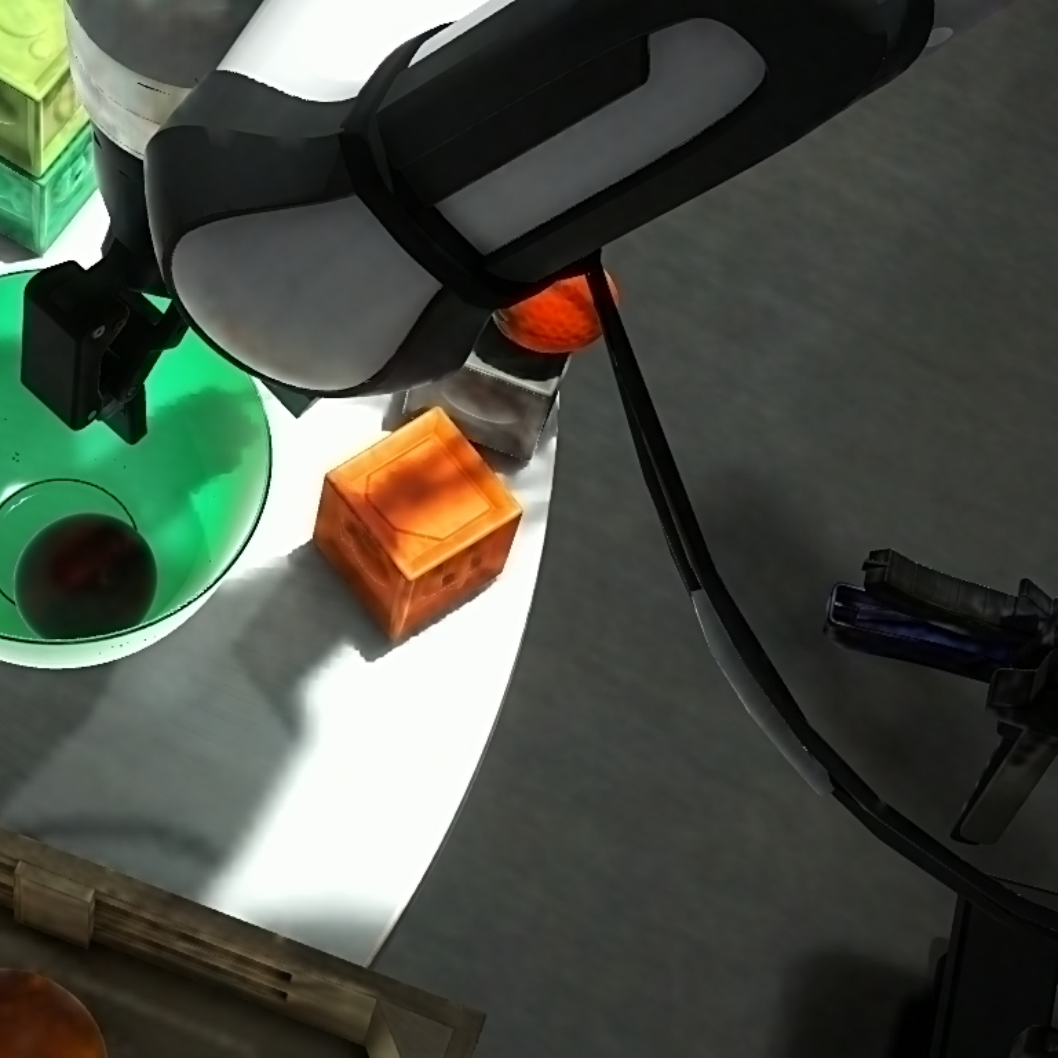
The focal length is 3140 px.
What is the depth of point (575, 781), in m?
1.970
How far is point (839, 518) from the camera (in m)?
2.072
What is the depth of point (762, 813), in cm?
197.2
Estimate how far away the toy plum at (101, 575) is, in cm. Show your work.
Actual size ≈ 5.2 cm
Endpoints: (13, 575), (156, 575)
Size in pixels = 156 - 13 = 143 px
Distance from the camera = focal length · actual size / size in pixels = 3140 · 5.2 / 143 = 114.2 cm
